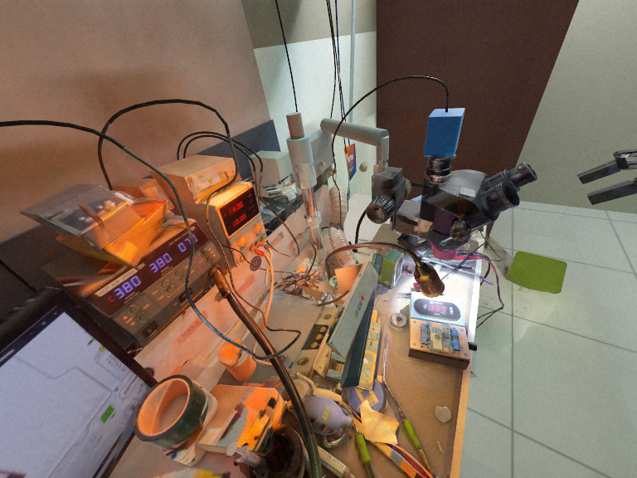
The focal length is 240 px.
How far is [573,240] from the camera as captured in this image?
1.717 metres

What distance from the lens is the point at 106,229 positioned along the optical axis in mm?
341

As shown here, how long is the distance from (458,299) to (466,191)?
0.983ft

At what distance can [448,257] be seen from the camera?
513 mm

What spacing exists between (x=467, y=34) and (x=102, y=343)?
1.781 m

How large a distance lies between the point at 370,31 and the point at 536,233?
1.849m

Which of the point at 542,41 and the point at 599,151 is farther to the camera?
the point at 599,151

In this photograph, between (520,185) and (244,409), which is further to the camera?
(244,409)

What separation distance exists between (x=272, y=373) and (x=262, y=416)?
8.4 centimetres

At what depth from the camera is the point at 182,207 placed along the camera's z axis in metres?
0.308

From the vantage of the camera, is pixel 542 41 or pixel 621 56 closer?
pixel 542 41

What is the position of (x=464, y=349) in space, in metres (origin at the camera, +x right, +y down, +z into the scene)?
(0.297, 0.226, 0.485)

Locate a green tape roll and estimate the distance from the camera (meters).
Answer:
(194,419), 0.416 meters

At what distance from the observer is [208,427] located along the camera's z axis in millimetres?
440

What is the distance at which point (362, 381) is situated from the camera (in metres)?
0.495

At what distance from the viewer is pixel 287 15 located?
2.746 ft

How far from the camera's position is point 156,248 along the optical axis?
40.0 cm

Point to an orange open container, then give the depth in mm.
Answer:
(123,221), 363 mm

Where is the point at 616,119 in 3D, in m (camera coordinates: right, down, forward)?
(1.998, -0.803, 1.593)

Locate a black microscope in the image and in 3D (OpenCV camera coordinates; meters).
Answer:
(471,207), at (0.254, -0.052, 0.394)
